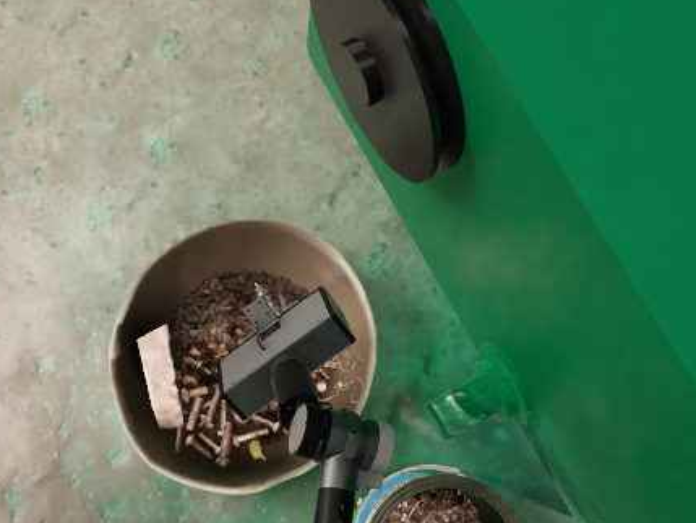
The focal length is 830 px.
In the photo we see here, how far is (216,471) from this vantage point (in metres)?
1.023

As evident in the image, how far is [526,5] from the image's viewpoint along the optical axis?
1.916 ft

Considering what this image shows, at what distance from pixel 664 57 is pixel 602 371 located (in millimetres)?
238

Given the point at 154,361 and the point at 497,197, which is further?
the point at 154,361

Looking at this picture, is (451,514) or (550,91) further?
(451,514)

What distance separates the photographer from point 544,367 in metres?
0.768

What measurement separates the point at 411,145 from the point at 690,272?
0.260 meters

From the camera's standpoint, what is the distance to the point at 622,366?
2.023 ft

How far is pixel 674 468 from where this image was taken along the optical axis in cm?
61.9

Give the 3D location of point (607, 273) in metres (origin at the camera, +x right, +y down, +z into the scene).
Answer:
(0.176, 0.008, 0.569)

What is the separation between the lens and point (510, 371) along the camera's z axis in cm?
83.4

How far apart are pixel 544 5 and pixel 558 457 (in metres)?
0.469

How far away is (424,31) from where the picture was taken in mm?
629

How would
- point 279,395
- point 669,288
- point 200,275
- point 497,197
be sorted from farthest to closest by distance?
1. point 200,275
2. point 279,395
3. point 497,197
4. point 669,288

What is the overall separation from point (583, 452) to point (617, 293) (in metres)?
0.264

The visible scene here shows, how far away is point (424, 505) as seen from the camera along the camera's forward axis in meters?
1.072

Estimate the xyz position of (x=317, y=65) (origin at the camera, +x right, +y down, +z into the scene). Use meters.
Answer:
(-0.037, -0.232, 0.986)
